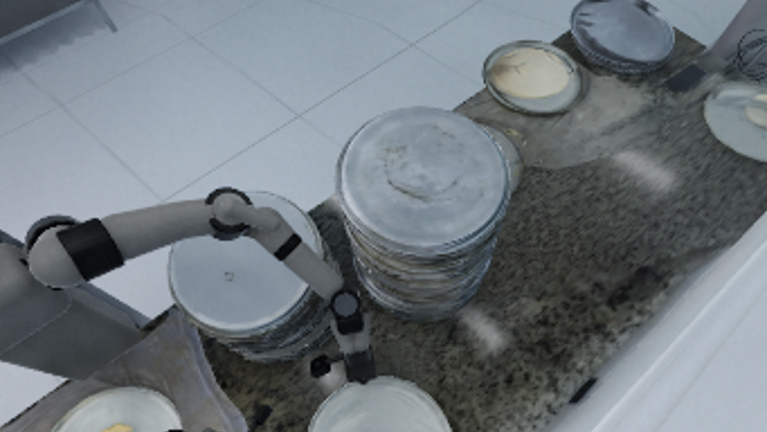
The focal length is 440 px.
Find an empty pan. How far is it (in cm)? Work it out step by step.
Pixel: (617, 23)
Edges: (571, 12), (672, 46)
Span in the image = √((672 − 571)² + (46 − 12)²) = 107 px
Real span ≈ 36.2 cm
Depth = focal length × real span / span in the image = 440 × 36.2 / 107 = 148.9 cm
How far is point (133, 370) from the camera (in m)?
1.142
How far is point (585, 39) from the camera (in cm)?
152.6
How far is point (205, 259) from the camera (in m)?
1.005
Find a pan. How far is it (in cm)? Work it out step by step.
Pixel: (574, 68)
Edges: (483, 77), (581, 77)
Span in the image = 581 − 483 = 98 px
Real span ≈ 34.5 cm
Depth = focal length × real span / span in the image = 440 × 34.5 / 98 = 154.9 cm
